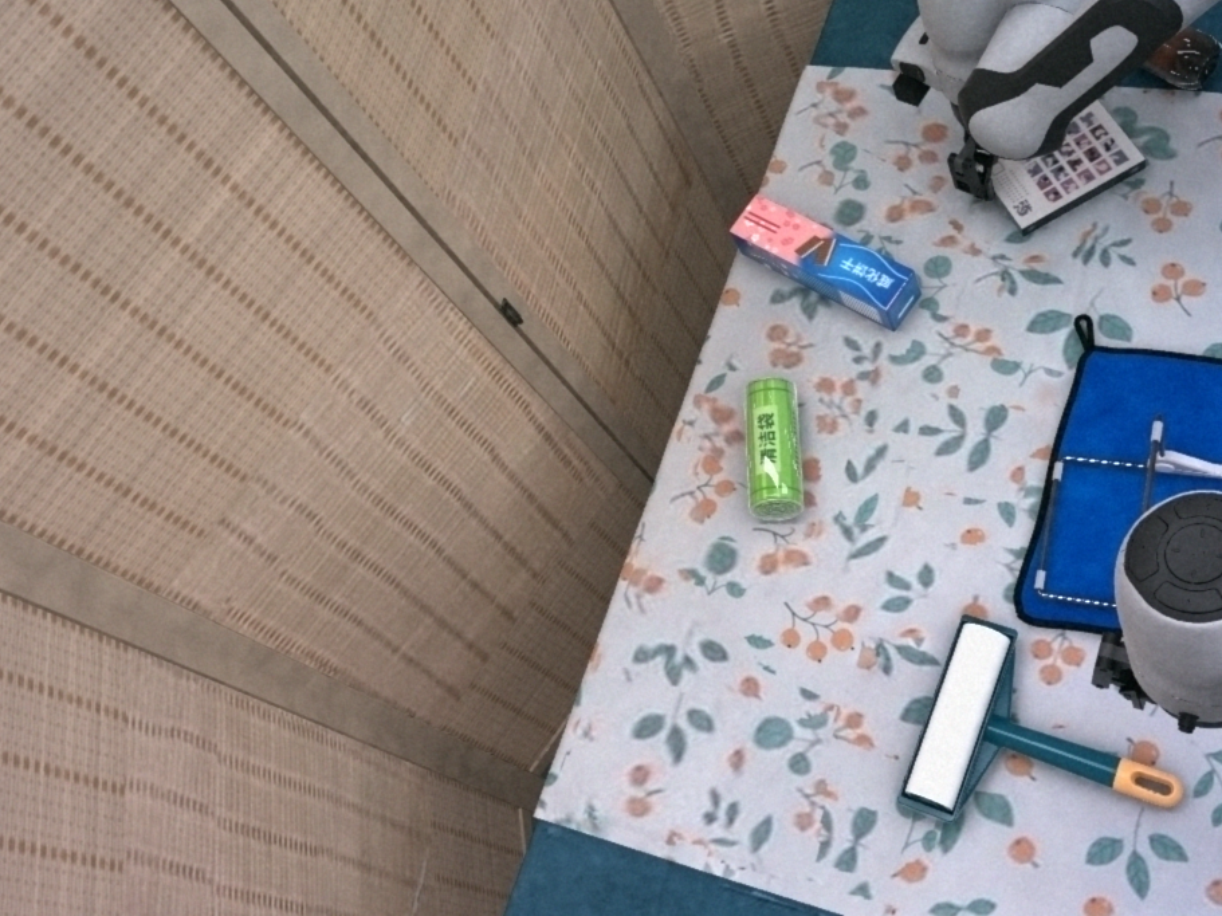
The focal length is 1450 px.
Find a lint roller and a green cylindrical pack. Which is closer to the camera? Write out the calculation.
Lint roller: at (983, 683), depth ≈ 131.4 cm
Green cylindrical pack: at (762, 415), depth ≈ 148.0 cm
Compare the depths: 131.4 < 148.0
Closer: lint roller
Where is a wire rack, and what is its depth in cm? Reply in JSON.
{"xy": [1185, 467], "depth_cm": 134.9}
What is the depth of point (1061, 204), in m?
1.506
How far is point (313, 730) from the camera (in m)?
1.648
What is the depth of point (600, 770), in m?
1.448
